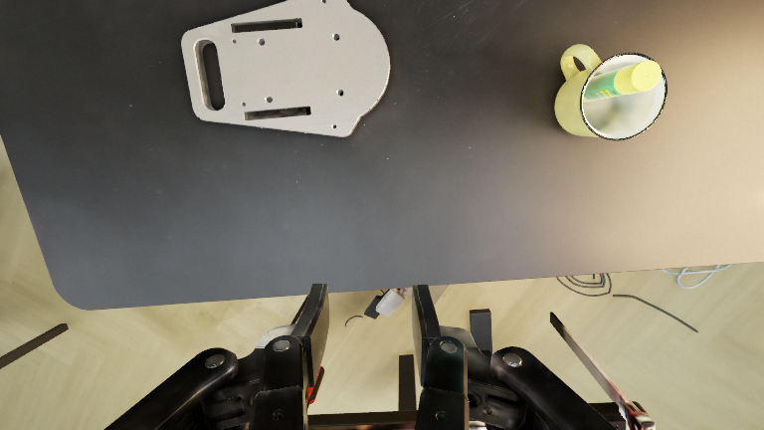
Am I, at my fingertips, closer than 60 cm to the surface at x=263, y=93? yep
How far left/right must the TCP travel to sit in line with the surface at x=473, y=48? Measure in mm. 130 mm right
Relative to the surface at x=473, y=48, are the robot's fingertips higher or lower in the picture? lower
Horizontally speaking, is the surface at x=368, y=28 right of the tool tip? nope
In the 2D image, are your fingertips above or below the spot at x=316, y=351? above
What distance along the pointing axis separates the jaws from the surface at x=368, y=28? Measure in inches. 14.4 in
